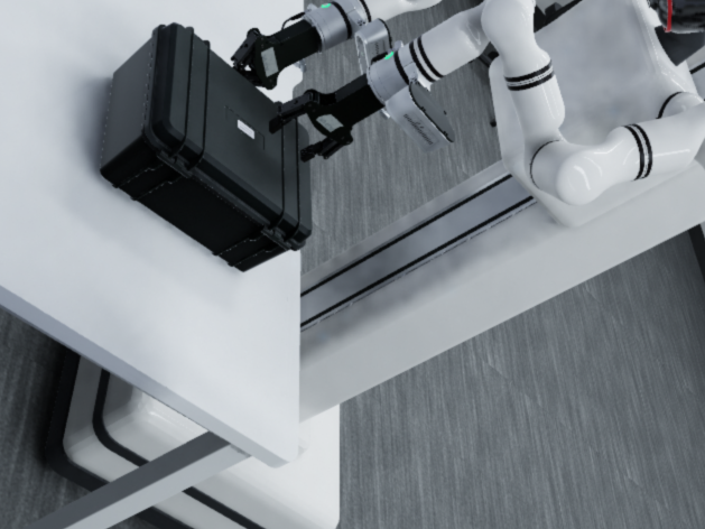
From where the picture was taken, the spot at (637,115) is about 5 ft away.
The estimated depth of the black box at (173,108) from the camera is 4 ft.
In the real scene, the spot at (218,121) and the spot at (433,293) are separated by 2 ft, point to point.
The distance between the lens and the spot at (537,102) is 4 ft.
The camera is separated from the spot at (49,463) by 7 ft.
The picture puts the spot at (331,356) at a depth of 6 ft.
